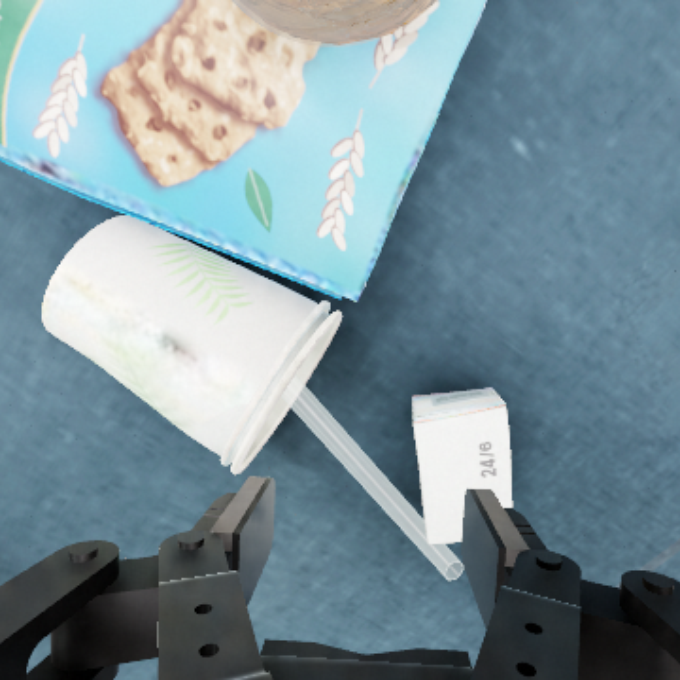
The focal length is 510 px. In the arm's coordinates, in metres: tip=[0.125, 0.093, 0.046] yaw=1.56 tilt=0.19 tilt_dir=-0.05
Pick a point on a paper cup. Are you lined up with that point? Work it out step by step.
Paper cup: pixel (195, 331)
Where the gripper would land: (374, 397)
Gap right in the picture: about -0.057 m
Gap up in the picture: about 0.043 m
Picture right, in the arm's axes = (cos(yaw), sin(yaw)) = (cos(1.56), sin(1.56)) = (0.011, 1.000)
Picture up, in the arm's axes = (-sin(yaw), cos(yaw)) = (-1.000, 0.011)
Move = gap right * picture right + gap up * picture up = -0.057 * (0.011, 1.000) + 0.043 * (-1.000, 0.011) = (-0.044, -0.057) m
Target = tip + move = (0.125, 0.093) + (-0.044, -0.057) = (0.081, 0.036) m
Distance to move = sqrt((-0.044)^2 + (-0.057)^2) = 0.072 m
Lined up (within 0.02 m)? 0.072 >= 0.02, so no
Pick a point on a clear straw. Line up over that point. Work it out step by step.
Clear straw: pixel (405, 520)
Where the gripper would land: (374, 397)
Gap right in the picture: about 0.017 m
Gap up in the picture: about -0.052 m
Picture right, in the arm's axes = (cos(yaw), sin(yaw)) = (cos(1.56), sin(1.56)) = (0.011, 1.000)
Picture up, in the arm's axes = (-sin(yaw), cos(yaw)) = (-1.000, 0.011)
Move = gap right * picture right + gap up * picture up = 0.017 * (0.011, 1.000) + (-0.052) * (-1.000, 0.011) = (0.052, 0.016) m
Target = tip + move = (0.125, 0.093) + (0.052, 0.016) = (0.177, 0.109) m
Distance to move = sqrt(0.052^2 + 0.016^2) = 0.054 m
Lined up before moving (within 0.02 m)? 0.054 >= 0.02, so no
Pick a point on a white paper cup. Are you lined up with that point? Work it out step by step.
White paper cup: pixel (274, 399)
Where the gripper would land: (374, 397)
Gap right in the picture: about -0.030 m
Gap up in the picture: about 0.027 m
Picture right, in the arm's axes = (cos(yaw), sin(yaw)) = (cos(1.56), sin(1.56)) = (0.011, 1.000)
Picture up, in the arm's axes = (-sin(yaw), cos(yaw)) = (-1.000, 0.011)
Move = gap right * picture right + gap up * picture up = -0.030 * (0.011, 1.000) + 0.027 * (-1.000, 0.011) = (-0.027, -0.030) m
Target = tip + move = (0.125, 0.093) + (-0.027, -0.030) = (0.098, 0.063) m
Distance to move = sqrt((-0.027)^2 + (-0.030)^2) = 0.040 m
Lined up (within 0.02 m)? 0.040 >= 0.02, so no
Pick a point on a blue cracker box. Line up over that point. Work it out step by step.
Blue cracker box: pixel (55, 106)
Where the gripper would land: (374, 397)
Gap right in the picture: about -0.100 m
Gap up in the picture: about 0.110 m
Picture right, in the arm's axes = (cos(yaw), sin(yaw)) = (cos(1.56), sin(1.56)) = (0.011, 1.000)
Picture up, in the arm's axes = (-sin(yaw), cos(yaw)) = (-1.000, 0.011)
Move = gap right * picture right + gap up * picture up = -0.100 * (0.011, 1.000) + 0.110 * (-1.000, 0.011) = (-0.111, -0.099) m
Target = tip + move = (0.125, 0.093) + (-0.111, -0.099) = (0.014, -0.006) m
Distance to move = sqrt((-0.111)^2 + (-0.099)^2) = 0.149 m
Lined up before moving (within 0.02 m)? 0.149 >= 0.02, so no
